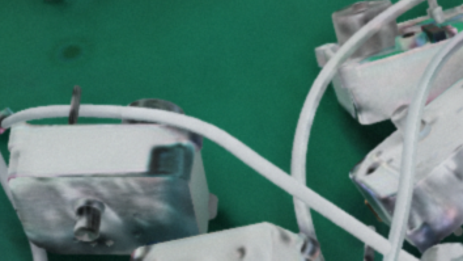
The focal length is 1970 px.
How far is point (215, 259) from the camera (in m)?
0.662
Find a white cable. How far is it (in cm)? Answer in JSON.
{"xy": [308, 120], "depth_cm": 70.6}
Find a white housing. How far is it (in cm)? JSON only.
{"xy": [160, 164], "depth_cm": 68.3}
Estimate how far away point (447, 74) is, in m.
0.717
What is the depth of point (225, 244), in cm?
66.2
